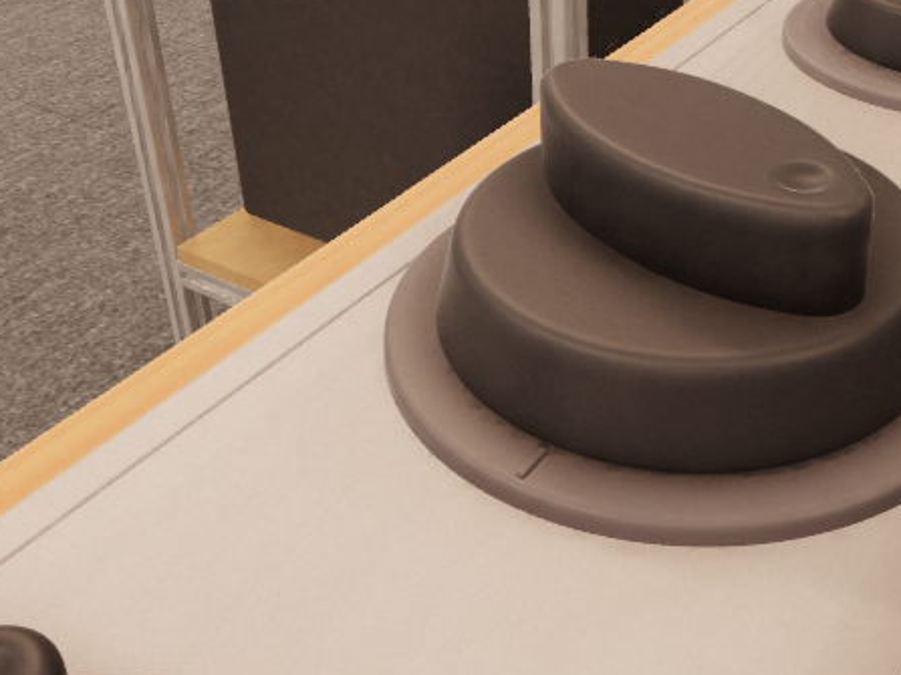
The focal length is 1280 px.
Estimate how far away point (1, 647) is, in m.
0.064
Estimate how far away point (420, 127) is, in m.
0.725
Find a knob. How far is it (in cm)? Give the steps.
Pixel: (698, 266)
Opposite edges: (638, 469), (761, 101)
Apparent size = √((761 − 638)² + (469 − 101)²) = 388 px
Actual size ≈ 3.5 cm
Depth = focal length × actual size / apparent size = 1280 × 3.5 / 388 = 11.5 cm
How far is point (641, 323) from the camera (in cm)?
10.5
